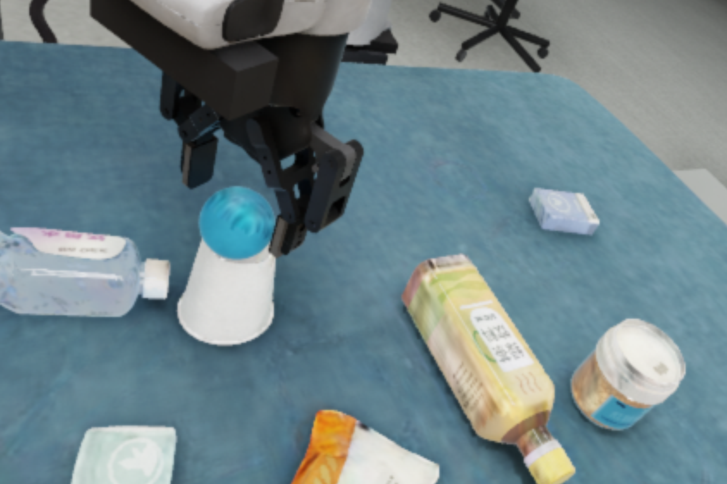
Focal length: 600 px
Operator: What's the grasp width for the yellow tea bottle at 515,400 in metres? No need to be exact. Tell me briefly.
Robot: The yellow tea bottle at 515,400: about 0.07 m.
Operator: Next, the distance between the yellow tea bottle at 515,400 and the blue ball at 248,217. Answer in metres. No need to be exact. Tell me briefly.
Robot: Somewhere around 0.24 m.
